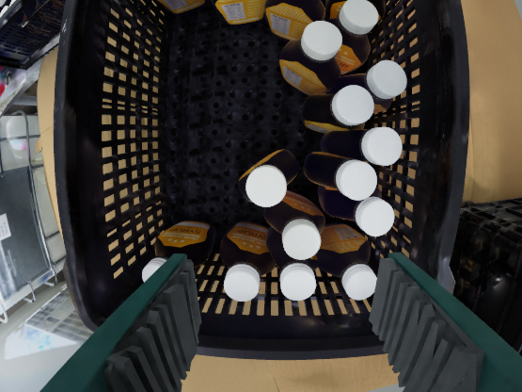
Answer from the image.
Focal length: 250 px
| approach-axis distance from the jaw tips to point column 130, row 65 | 21.0 centimetres |
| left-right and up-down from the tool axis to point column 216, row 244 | left by 10.3 centimetres, down by 11.3 centimetres |
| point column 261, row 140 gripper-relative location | left by 2.6 centimetres, up by 5.5 centimetres, forward by 32.4 centimetres |
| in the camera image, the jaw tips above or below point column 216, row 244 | below |
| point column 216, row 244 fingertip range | 36.1 centimetres |
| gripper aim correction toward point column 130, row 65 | left by 18.3 centimetres, up by 15.7 centimetres |
